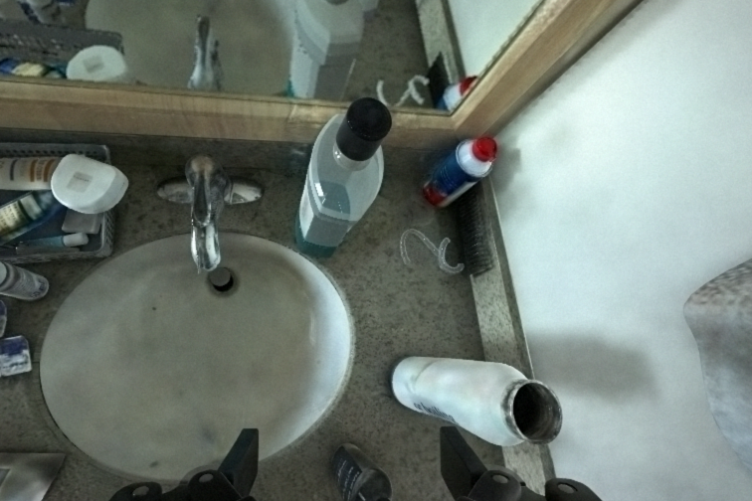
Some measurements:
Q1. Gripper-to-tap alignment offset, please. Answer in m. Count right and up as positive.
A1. [-0.173, 0.212]

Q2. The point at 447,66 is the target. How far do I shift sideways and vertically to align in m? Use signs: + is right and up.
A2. [0.125, 0.337]

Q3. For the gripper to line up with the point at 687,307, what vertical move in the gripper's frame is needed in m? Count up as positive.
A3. 0.059

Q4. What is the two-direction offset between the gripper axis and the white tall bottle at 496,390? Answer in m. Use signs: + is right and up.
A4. [0.135, -0.018]

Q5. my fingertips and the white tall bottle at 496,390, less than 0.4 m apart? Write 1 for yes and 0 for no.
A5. 1

